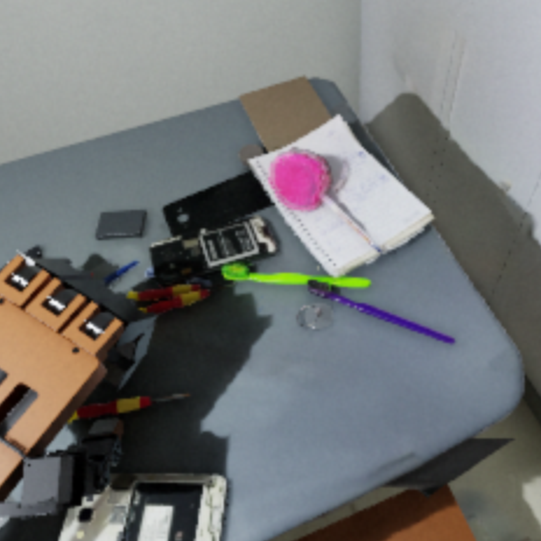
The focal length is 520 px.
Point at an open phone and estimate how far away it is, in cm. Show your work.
Location: (127, 518)
Opposite edges: (65, 516), (223, 520)
Apparent span = √((223 − 65)² + (520 − 516)²) = 158 px
Real span ≈ 14.6 cm
Distance = focal length × real span ÷ apparent span = 520 × 14.6 ÷ 158 = 48.1 cm
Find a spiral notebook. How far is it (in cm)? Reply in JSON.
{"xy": [378, 201], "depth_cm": 66.9}
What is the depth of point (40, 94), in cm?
126.0
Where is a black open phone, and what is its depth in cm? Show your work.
Location: (187, 253)
Opposite edges: (151, 267), (272, 234)
Apparent span = √((272 − 151)² + (267 − 234)²) = 125 px
Real span ≈ 15.2 cm
Distance = focal length × real span ÷ apparent span = 520 × 15.2 ÷ 125 = 63.2 cm
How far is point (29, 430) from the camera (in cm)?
38.1
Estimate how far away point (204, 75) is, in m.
1.389
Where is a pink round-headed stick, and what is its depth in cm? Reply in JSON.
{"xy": [304, 180], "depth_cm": 62.8}
